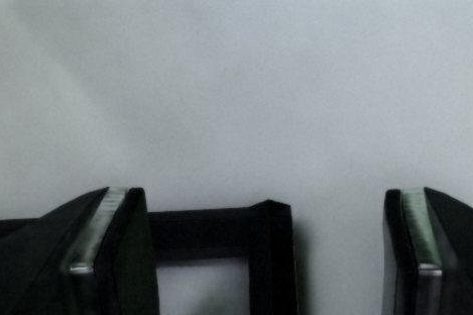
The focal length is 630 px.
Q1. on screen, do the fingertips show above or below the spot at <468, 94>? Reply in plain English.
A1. In the image, the fingertips are below the spot at <468, 94>.

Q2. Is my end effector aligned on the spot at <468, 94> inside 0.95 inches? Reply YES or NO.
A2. NO

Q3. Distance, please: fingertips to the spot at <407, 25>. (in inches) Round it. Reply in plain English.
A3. 3 inches, roughly.

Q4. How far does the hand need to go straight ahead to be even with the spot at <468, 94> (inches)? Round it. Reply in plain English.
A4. About 2 inches along the axis.

